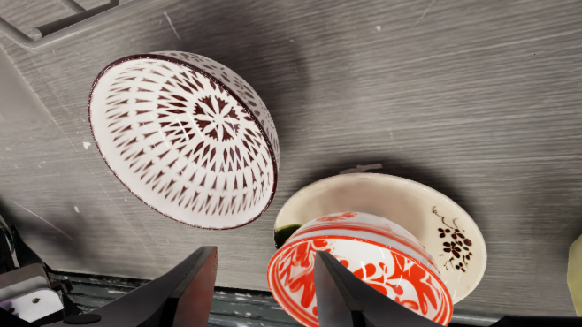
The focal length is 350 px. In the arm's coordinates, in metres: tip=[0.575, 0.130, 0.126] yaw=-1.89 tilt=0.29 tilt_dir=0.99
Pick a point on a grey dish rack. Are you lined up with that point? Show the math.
Grey dish rack: pixel (59, 34)
Where the gripper would land: (324, 116)
Offset right in the image ≈ -0.081 m
Offset up in the image ≈ 0.068 m
Image right, in the arm's axes = (cos(yaw), sin(yaw)) = (cos(-1.89), sin(-1.89)) = (-0.314, -0.949)
Image up, in the arm's axes = (-sin(yaw), cos(yaw)) = (0.949, -0.314)
Move = offset right × image right + offset up × image up = -0.081 × (-0.314, -0.949) + 0.068 × (0.949, -0.314) = (0.090, 0.056) m
Target = tip + move = (0.575, 0.130) + (0.090, 0.056) = (0.665, 0.186) m
Distance to move = √(0.090² + 0.056²) = 0.106 m
Lined up (within 0.02 m)? 0.106 ≥ 0.02, so no
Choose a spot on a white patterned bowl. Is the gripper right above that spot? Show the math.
White patterned bowl: pixel (216, 134)
Where the gripper would land: (324, 116)
Offset right in the image ≈ -0.071 m
Offset up in the image ≈ -0.022 m
Image right, in the arm's axes = (cos(yaw), sin(yaw)) = (cos(-1.89), sin(-1.89)) = (-0.314, -0.949)
Image up, in the arm's axes = (-sin(yaw), cos(yaw)) = (0.949, -0.314)
Move = offset right × image right + offset up × image up = -0.071 × (-0.314, -0.949) + (-0.022) × (0.949, -0.314) = (0.001, 0.074) m
Target = tip + move = (0.575, 0.130) + (0.001, 0.074) = (0.576, 0.204) m
Distance to move = √(0.001² + 0.074²) = 0.074 m
Lined up (within 0.02 m)? 0.074 ≥ 0.02, so no
